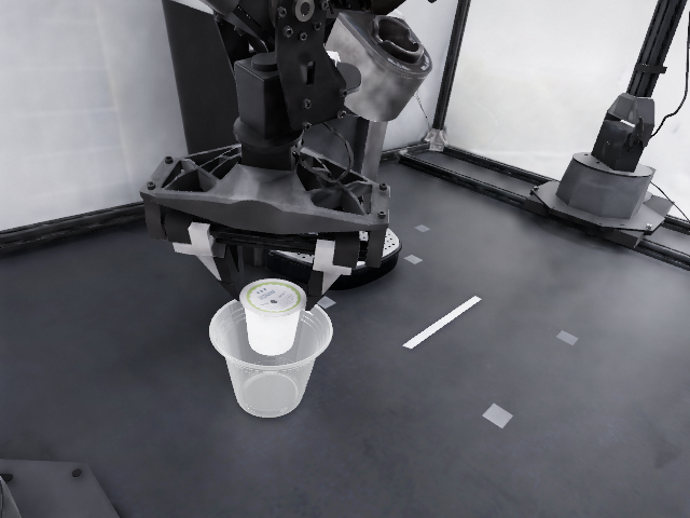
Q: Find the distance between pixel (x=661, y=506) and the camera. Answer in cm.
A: 34.2 cm
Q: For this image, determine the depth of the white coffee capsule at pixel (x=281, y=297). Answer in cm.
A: 35.4 cm
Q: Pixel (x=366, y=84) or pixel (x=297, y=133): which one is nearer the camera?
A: Pixel (x=297, y=133)
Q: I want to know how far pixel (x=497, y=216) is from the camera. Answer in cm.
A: 81.0 cm
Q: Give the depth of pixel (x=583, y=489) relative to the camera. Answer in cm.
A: 34.7 cm
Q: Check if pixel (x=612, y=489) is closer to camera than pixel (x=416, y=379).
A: Yep
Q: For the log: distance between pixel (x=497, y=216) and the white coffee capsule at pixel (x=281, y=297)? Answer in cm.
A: 56.6 cm
